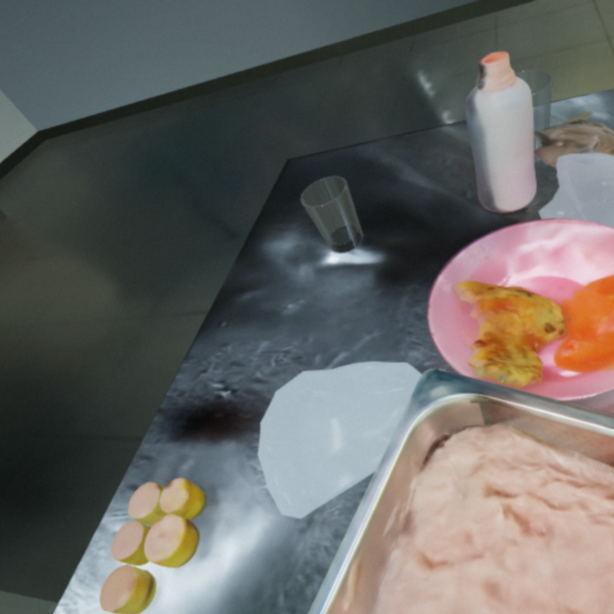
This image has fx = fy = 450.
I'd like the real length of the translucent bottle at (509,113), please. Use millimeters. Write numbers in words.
One hundred fifty-one millimetres

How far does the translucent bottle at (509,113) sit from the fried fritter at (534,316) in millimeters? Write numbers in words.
Two hundred twenty-six millimetres

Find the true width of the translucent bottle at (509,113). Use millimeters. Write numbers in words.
Seventy millimetres

